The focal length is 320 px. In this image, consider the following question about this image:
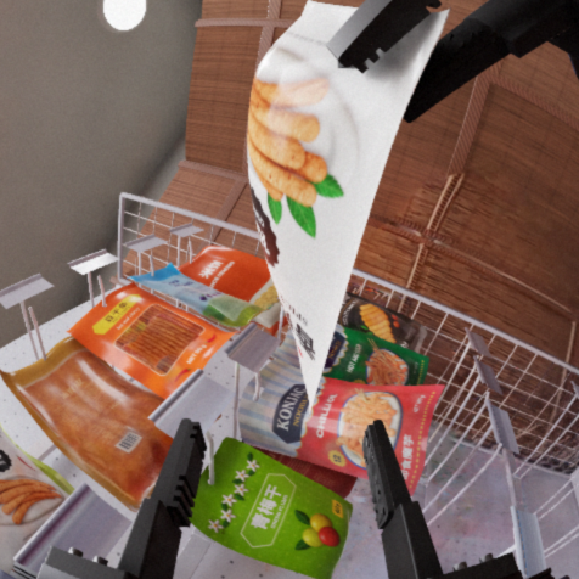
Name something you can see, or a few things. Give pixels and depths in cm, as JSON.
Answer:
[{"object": "white wire rack", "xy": [492, 490], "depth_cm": 54.2}, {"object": "green plum packet", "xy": [245, 494], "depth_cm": 29.2}]

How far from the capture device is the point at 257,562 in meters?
0.354

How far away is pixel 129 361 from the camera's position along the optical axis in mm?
386

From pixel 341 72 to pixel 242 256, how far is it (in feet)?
2.025

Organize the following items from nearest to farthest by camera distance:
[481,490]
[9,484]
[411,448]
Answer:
[9,484] → [411,448] → [481,490]

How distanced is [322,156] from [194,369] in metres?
0.352

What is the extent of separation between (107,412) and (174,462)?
0.985ft

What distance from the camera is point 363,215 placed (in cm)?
9.4

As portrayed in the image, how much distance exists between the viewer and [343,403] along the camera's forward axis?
0.356 metres

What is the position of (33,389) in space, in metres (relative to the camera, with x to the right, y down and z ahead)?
(-0.340, 0.126, 0.306)

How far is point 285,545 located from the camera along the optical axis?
244mm

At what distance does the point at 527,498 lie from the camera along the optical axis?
52.0cm

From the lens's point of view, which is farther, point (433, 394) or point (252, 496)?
point (433, 394)

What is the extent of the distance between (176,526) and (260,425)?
314 mm

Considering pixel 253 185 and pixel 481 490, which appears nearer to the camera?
pixel 253 185

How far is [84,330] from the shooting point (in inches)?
16.13

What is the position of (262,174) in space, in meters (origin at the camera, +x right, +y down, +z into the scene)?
(-0.011, -0.046, 0.120)

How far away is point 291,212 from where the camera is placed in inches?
4.66
